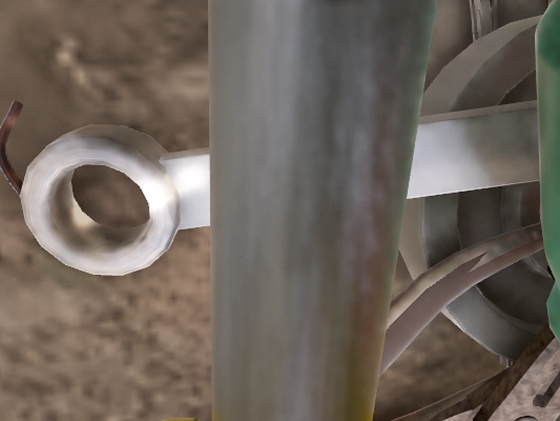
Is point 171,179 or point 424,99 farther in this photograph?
point 424,99

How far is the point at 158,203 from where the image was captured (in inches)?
5.95

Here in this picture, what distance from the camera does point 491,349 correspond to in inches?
7.29

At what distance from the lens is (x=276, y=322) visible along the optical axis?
62 mm

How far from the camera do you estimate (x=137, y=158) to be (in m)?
0.146

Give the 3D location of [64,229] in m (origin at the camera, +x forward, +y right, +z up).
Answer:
(0.159, -0.062, -0.006)

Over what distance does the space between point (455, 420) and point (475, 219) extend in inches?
2.77

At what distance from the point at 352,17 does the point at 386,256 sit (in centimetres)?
2.7

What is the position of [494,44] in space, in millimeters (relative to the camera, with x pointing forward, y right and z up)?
(171, 67, 52)

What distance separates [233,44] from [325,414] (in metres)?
0.044

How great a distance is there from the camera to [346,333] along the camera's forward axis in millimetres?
63

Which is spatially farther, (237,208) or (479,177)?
(479,177)

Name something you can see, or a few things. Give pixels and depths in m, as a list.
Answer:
- silver ring spanner (70, 236): 0.159 m
- brownish pliers (467, 265): 0.161 m

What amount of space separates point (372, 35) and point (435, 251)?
134 mm

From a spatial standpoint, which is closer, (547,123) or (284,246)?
(284,246)

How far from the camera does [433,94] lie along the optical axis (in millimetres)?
182

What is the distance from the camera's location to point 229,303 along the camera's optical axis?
65mm

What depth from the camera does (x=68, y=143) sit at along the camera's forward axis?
0.474 ft
